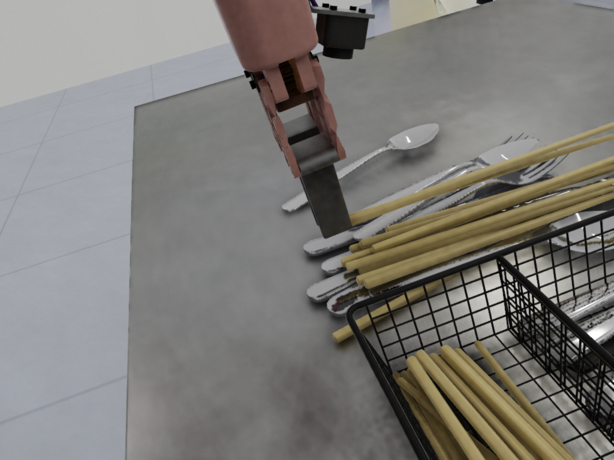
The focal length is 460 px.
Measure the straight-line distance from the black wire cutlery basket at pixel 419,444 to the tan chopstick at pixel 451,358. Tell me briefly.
roughly 7.9 cm
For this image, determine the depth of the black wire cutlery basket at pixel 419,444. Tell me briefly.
Roughly 18.1 cm.
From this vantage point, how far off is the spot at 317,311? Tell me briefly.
32.1 cm or so.
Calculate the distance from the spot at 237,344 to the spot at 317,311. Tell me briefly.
Roughly 5.9 cm.
